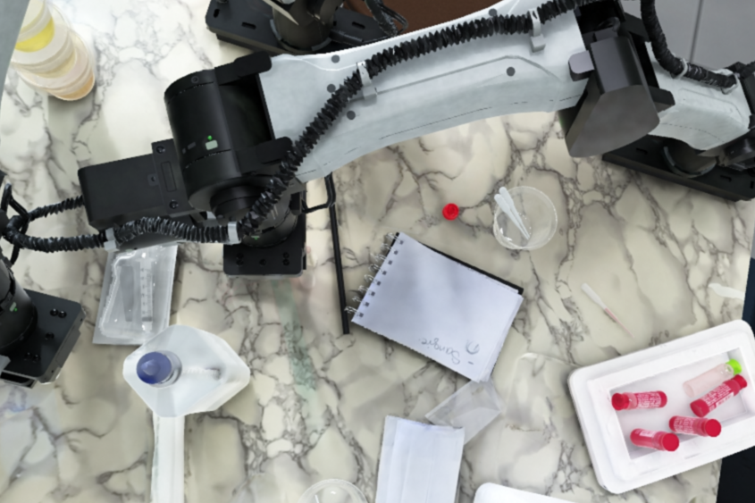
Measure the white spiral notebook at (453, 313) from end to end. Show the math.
Physical size ~ 15.6 cm
Endpoints: (375, 277), (505, 337)
Size in pixels = sqrt((505 - 375)**2 + (337 - 277)**2) = 143 px
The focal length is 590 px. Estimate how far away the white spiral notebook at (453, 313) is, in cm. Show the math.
Distance = focal length * physical size / size in pixels = 590 * 15.6 / 143 = 64.4 cm
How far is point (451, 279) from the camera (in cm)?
64.3
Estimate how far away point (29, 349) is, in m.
0.440
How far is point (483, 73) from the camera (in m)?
0.330
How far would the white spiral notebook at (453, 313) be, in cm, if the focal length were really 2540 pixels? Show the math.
Distance = focal length * physical size / size in pixels = 2540 * 15.6 / 143 = 277.1 cm
